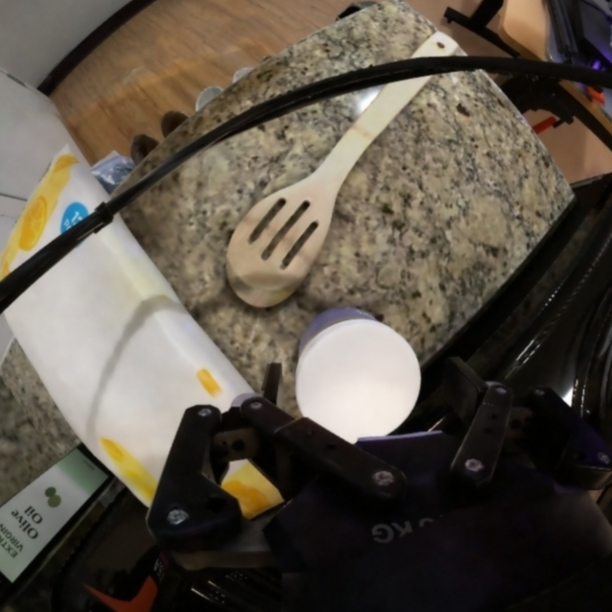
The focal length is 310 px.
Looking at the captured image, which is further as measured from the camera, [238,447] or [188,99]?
[188,99]

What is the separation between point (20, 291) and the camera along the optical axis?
0.074 meters

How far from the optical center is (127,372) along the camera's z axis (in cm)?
17.4

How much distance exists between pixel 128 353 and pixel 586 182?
1.535ft

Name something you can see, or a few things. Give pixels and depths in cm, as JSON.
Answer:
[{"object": "slotted wooden spatula", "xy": [268, 290], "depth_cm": 21.5}]

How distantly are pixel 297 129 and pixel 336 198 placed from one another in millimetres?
64

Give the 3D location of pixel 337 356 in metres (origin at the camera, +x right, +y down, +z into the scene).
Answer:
(0.015, 0.024, 0.148)

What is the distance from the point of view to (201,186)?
0.218m

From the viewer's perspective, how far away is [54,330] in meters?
0.175

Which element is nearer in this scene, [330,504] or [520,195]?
[330,504]

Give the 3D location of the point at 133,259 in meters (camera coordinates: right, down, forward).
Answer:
(-0.115, -0.031, 0.186)

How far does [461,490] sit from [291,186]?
0.672 ft

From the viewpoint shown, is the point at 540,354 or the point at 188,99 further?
the point at 188,99

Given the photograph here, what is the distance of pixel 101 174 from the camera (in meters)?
0.453

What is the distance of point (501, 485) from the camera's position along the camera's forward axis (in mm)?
64

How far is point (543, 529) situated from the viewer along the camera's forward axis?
3.0 cm

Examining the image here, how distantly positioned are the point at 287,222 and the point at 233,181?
5.2cm

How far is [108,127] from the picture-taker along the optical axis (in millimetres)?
995
